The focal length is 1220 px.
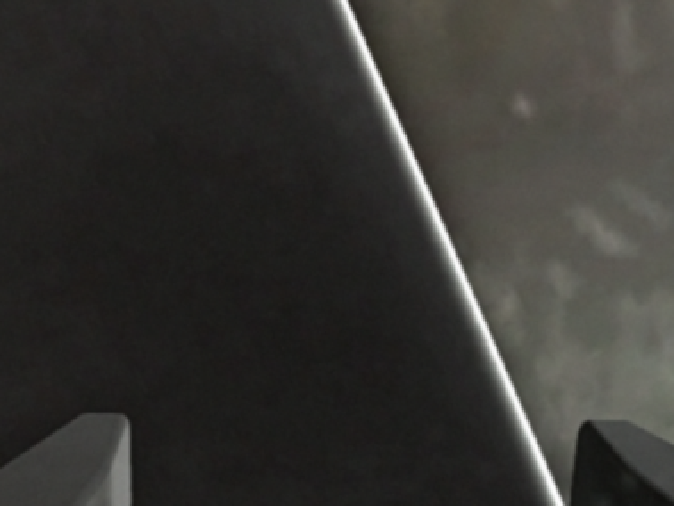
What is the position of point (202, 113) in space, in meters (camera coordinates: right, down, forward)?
(-0.013, -0.014, 0.121)

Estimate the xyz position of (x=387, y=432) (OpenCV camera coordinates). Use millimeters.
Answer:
(6, 20, 135)

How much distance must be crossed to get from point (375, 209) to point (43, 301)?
0.035 m

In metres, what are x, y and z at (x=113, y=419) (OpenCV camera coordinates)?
(-0.019, 0.014, 0.103)

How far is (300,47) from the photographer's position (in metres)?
0.120

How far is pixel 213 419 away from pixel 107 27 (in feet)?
0.143

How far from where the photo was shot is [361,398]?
13.3cm

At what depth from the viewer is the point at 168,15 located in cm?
11.8

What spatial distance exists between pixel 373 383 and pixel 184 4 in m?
0.045

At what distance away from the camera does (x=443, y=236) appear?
0.433 ft

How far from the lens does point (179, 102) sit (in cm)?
12.1

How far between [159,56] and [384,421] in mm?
47

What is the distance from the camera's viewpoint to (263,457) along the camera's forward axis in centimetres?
13.5

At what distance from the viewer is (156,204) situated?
0.123m

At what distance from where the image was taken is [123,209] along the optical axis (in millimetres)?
123

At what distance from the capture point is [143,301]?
12.7 centimetres

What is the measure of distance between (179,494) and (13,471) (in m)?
0.047
